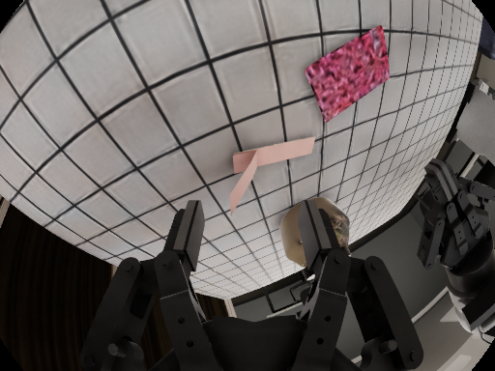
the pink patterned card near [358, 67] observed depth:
5 inches.
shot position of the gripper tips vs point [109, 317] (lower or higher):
Higher.
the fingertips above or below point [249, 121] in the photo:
Below.
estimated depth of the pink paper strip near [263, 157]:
6 inches.
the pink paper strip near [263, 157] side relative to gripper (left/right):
Right.
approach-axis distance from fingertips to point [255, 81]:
2 inches.
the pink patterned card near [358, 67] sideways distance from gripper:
3 inches right.
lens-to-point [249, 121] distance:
5 inches.
